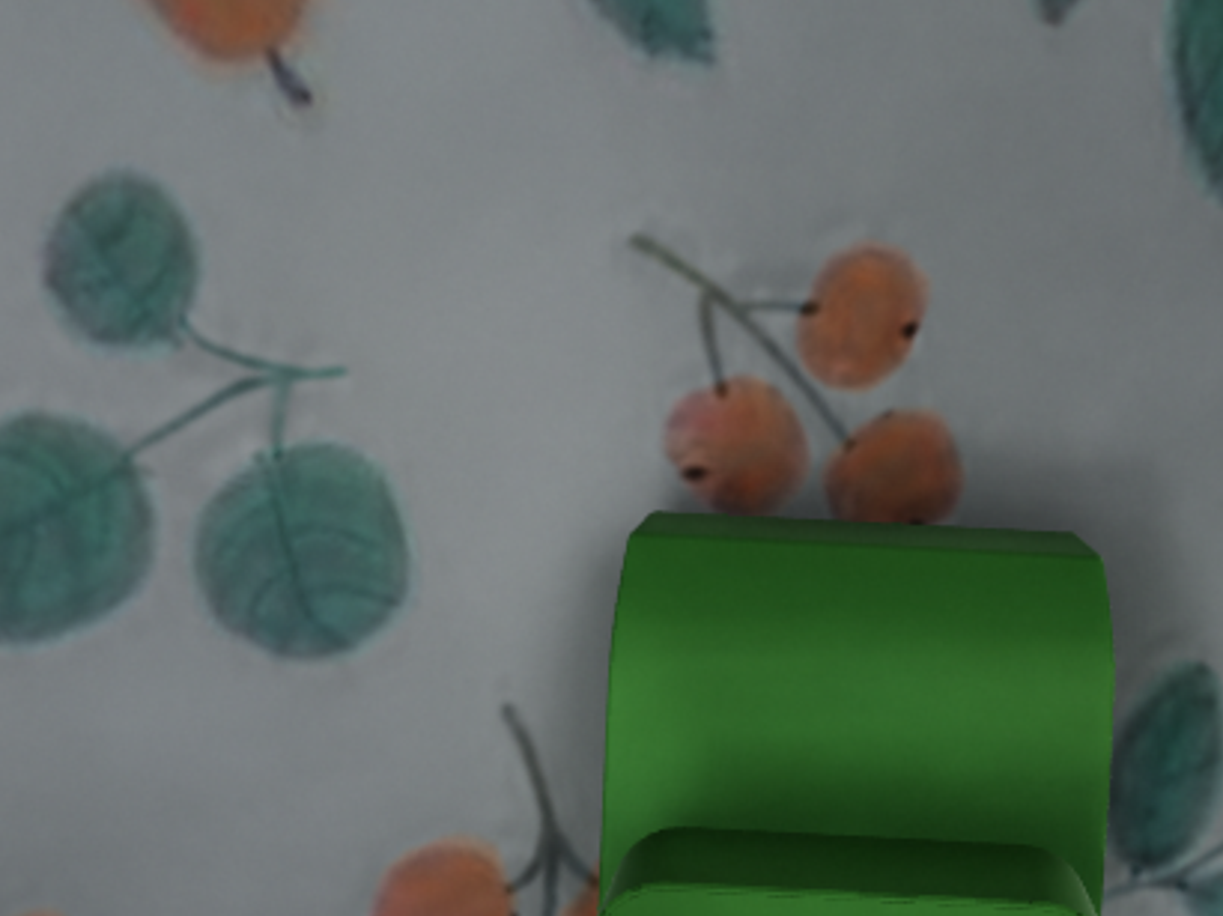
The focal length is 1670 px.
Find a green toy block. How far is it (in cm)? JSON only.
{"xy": [815, 893], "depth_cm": 18.3}
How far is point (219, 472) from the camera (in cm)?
24.1
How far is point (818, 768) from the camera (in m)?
0.204
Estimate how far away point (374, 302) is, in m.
0.239
